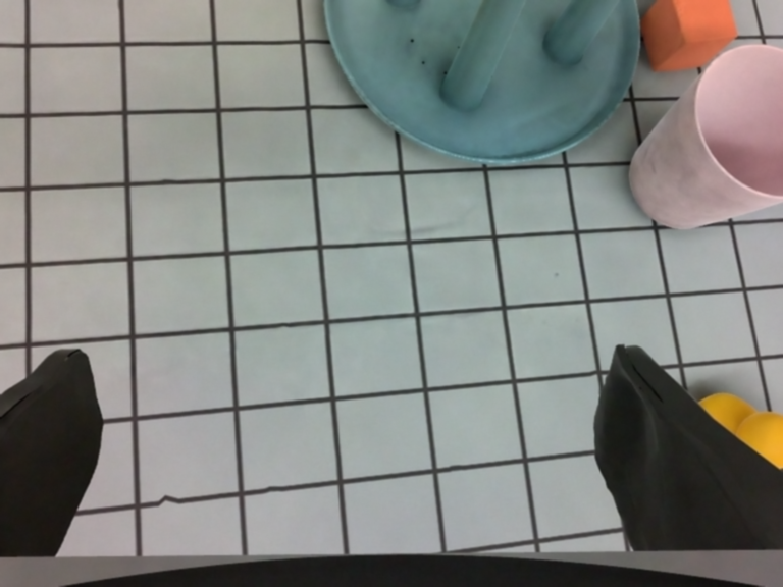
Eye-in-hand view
fingertip-to-spot at pixel column 136, row 35 lateral offset - 12.9 centimeters to the left
fingertips to the spot at pixel column 154, row 72 along approach axis - 26.1 centimeters
the spot at pixel column 154, row 72 left/right of gripper - Left
the spot at pixel column 326, row 487 range from camera - 33.1 centimeters
